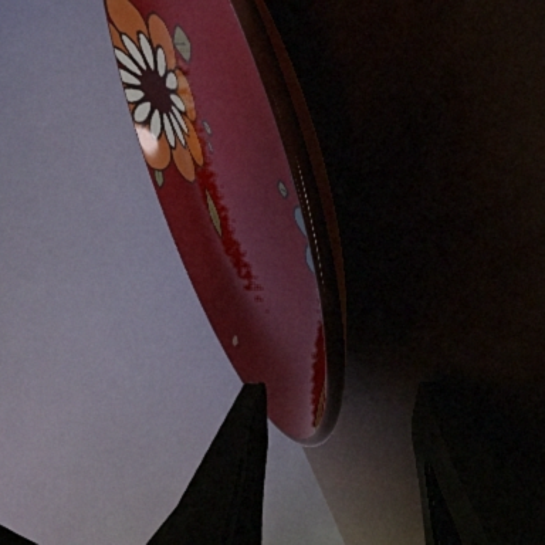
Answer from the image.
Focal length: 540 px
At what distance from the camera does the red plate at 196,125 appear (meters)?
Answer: It's about 0.179 metres away.
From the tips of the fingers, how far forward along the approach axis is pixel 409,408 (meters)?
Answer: Approx. 0.005 metres.
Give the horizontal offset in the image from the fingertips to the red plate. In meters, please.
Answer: Roughly 0.045 metres left.
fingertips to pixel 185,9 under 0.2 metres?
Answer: Yep.
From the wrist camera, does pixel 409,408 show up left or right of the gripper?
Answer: I'd say right.
